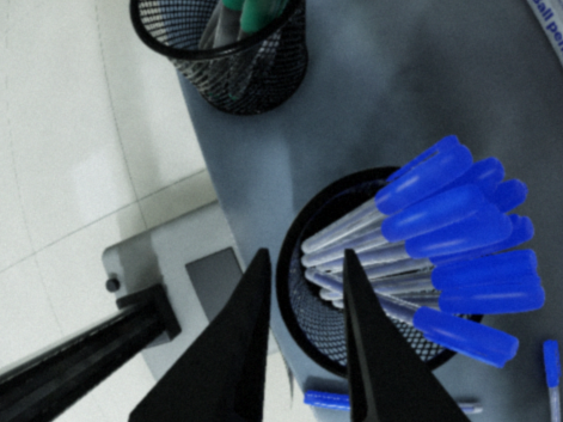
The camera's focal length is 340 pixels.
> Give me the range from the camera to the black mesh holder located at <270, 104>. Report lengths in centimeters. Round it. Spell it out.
twenty-two centimetres
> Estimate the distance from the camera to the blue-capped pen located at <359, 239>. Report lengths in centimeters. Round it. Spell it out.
fifteen centimetres
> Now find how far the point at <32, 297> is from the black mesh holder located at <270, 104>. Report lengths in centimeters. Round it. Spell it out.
one hundred fifty-five centimetres
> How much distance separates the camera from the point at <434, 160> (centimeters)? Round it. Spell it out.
ten centimetres
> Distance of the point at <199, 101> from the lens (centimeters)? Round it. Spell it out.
twenty-three centimetres
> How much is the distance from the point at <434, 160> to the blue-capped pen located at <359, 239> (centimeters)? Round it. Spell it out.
six centimetres
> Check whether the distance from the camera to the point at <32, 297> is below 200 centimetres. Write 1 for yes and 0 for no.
1
